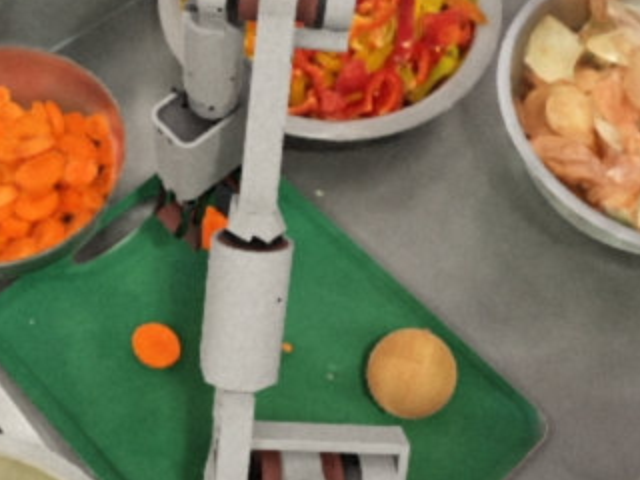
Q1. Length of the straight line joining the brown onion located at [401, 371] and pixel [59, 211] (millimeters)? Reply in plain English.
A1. Just about 345 millimeters.

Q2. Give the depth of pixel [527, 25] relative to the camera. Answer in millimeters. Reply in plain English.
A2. 956 millimeters or so.

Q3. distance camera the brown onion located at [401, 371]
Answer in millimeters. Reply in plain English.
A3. Somewhere near 843 millimeters.

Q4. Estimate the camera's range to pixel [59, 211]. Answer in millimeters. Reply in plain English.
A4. 935 millimeters.

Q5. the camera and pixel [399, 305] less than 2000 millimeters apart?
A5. Yes.

